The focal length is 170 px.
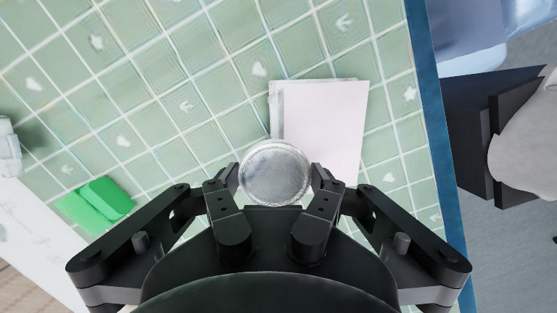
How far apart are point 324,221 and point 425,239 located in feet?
0.134

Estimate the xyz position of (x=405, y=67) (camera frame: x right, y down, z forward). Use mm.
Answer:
(141, -99, 184)

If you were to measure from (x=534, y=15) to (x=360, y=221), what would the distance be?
1.179 ft

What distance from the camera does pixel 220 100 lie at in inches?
7.71

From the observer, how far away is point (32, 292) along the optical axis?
1.500ft

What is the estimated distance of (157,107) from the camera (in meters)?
0.199

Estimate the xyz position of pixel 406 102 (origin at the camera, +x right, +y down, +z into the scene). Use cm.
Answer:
(15.2, -6.4, 19.6)

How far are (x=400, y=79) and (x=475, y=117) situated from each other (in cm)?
11.8

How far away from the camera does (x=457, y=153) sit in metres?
0.256

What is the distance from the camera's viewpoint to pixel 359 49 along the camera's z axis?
7.03 inches

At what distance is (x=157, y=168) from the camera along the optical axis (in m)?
0.225

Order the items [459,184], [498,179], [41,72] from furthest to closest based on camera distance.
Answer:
[459,184]
[498,179]
[41,72]

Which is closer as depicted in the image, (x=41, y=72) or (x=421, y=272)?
(x=421, y=272)

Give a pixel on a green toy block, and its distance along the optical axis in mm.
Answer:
[93, 208], 211 mm

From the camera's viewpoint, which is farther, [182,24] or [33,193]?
[33,193]

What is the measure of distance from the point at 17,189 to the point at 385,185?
0.522 metres

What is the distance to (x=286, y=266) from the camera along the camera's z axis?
2.19 inches

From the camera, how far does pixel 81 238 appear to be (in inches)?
10.42
